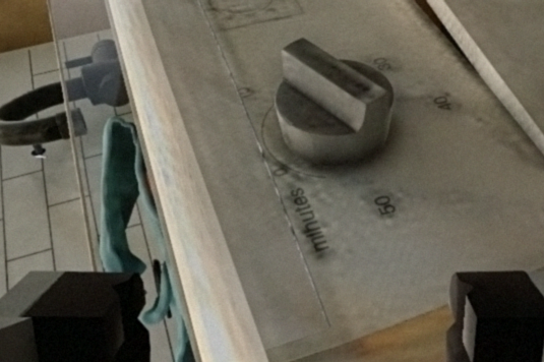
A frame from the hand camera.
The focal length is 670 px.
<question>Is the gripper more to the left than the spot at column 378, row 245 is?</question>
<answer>Yes</answer>
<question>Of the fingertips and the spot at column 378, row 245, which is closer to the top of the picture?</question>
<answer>The spot at column 378, row 245</answer>
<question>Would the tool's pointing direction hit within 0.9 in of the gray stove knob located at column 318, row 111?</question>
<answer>Yes</answer>
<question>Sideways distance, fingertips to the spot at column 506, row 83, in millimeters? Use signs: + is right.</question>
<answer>+66</answer>
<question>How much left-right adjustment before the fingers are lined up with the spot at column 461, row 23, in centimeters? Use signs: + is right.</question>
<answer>+5.4</answer>
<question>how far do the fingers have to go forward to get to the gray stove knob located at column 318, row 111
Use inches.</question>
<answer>5.0</answer>
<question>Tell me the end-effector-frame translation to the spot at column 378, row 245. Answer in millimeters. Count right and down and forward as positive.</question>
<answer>[+19, +26, +97]</answer>
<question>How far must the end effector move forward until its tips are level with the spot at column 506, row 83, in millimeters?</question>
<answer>148</answer>
